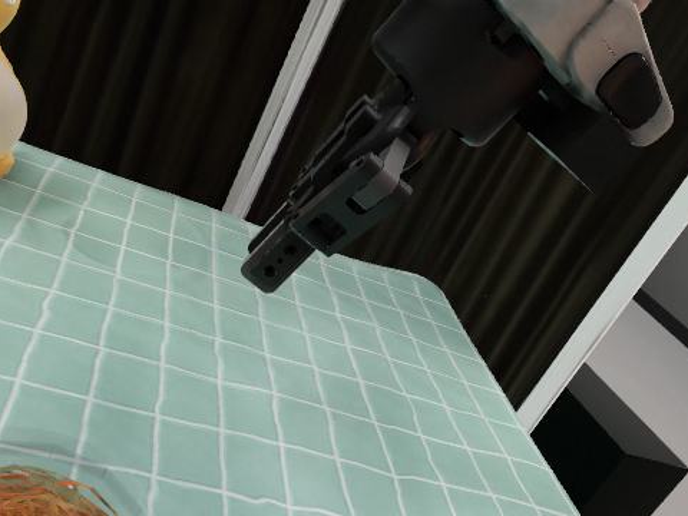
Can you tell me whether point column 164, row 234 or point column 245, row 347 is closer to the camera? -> Point column 245, row 347
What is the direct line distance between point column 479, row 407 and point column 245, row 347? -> 20.9 centimeters
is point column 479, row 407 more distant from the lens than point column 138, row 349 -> Yes
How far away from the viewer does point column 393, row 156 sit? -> 28.4 centimeters
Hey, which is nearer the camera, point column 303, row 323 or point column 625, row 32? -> Point column 625, row 32
